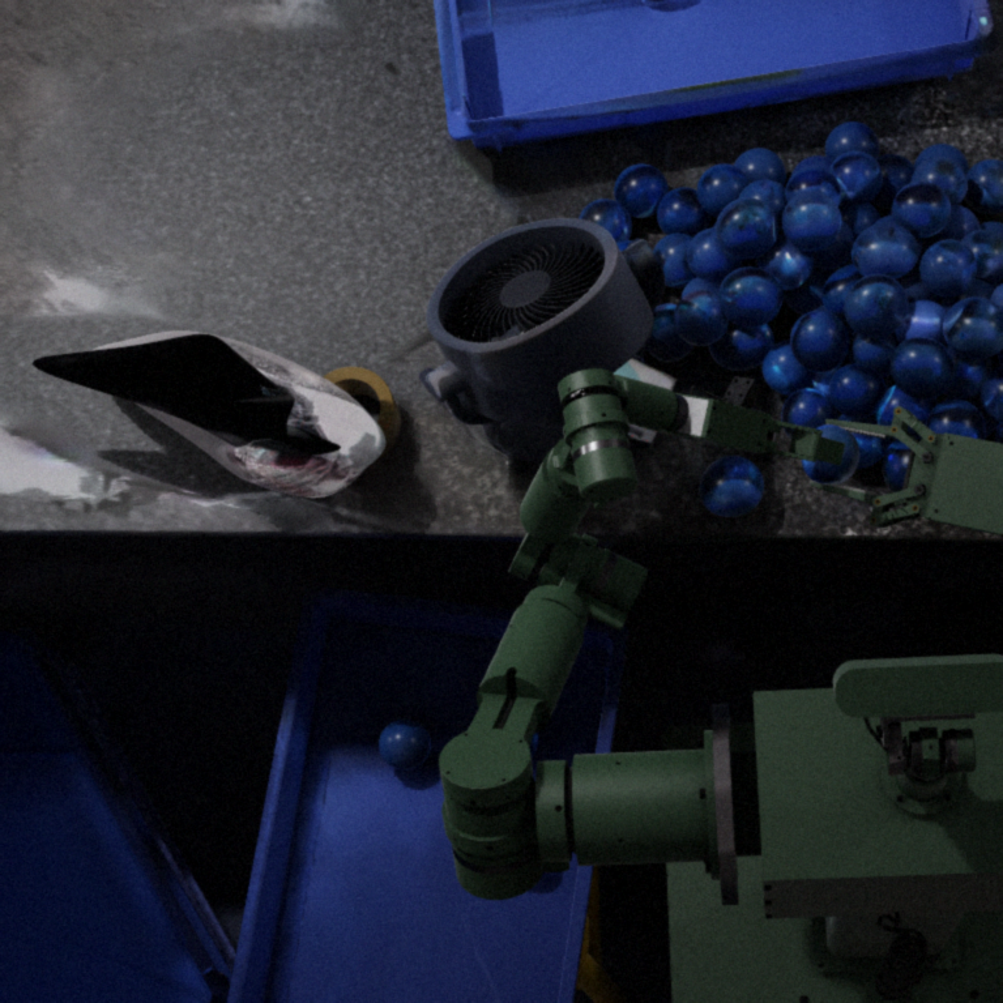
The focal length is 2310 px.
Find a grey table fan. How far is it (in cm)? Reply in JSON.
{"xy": [542, 334], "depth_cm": 240.8}
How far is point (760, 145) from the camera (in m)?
2.767
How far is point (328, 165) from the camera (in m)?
2.826
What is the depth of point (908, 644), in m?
3.318
